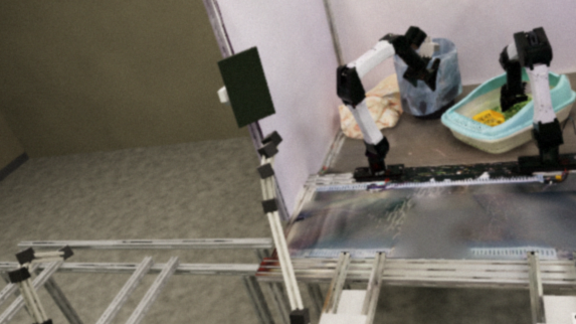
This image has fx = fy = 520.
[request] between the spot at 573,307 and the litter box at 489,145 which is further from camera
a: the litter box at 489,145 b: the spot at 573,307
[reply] a
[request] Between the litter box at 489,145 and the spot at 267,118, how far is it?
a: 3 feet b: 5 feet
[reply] a
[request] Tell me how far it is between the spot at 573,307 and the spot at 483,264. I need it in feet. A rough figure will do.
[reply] 1 foot.
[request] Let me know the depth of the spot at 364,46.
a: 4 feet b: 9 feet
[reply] b
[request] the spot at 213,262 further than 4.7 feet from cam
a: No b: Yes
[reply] b
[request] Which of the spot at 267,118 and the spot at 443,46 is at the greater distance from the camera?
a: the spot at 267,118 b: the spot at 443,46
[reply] b
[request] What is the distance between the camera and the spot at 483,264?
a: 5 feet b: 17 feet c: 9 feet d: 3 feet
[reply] a
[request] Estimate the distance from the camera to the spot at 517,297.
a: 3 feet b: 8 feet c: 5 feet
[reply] b
